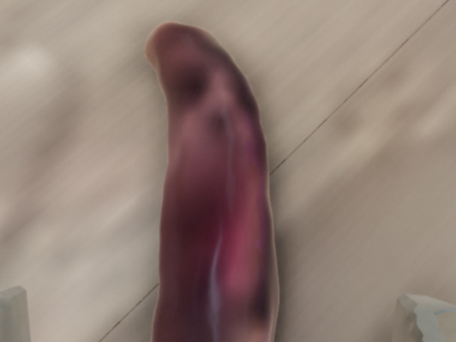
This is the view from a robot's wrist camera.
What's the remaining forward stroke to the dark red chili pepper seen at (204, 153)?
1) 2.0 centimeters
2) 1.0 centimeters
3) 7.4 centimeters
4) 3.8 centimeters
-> 4) 3.8 centimeters
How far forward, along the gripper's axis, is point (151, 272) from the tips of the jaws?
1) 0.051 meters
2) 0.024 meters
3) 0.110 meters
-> 1) 0.051 meters
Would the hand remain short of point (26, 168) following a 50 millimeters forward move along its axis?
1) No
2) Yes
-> 2) Yes
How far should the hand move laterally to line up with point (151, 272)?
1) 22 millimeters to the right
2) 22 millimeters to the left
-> 2) 22 millimeters to the left
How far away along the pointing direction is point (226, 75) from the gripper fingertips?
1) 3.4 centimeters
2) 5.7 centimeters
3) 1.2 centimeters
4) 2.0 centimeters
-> 2) 5.7 centimeters
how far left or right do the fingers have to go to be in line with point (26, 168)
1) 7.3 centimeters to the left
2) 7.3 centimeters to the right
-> 1) 7.3 centimeters to the left
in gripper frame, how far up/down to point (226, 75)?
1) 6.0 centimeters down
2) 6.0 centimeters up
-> 2) 6.0 centimeters up
